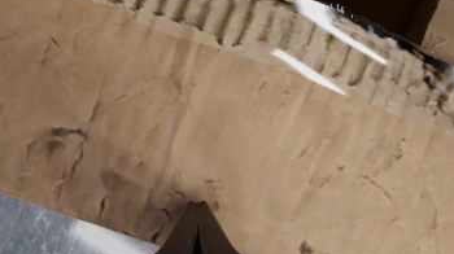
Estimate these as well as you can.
| the surface at column 341, row 145 L-R distance from jaws | 5 cm to the right |
| fingertip plane to the surface at column 183, row 26 | 3 cm |
| the surface at column 341, row 145 approach-axis distance ahead of gripper | 1 cm |
